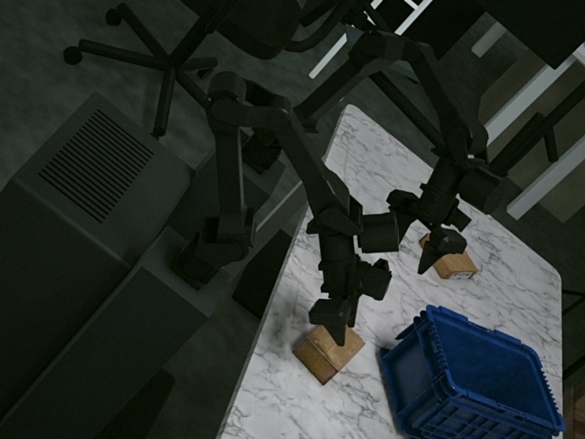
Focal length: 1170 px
the point at (575, 18) or the point at (64, 170) nearer to camera
Answer in JSON. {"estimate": "point at (64, 170)"}
Depth reading at the point at (327, 361) in cm? Answer in JSON. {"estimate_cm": 198}
What distance separates the blue storage crate at (457, 371) from the camera in cm? Answer in JSON. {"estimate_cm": 223}
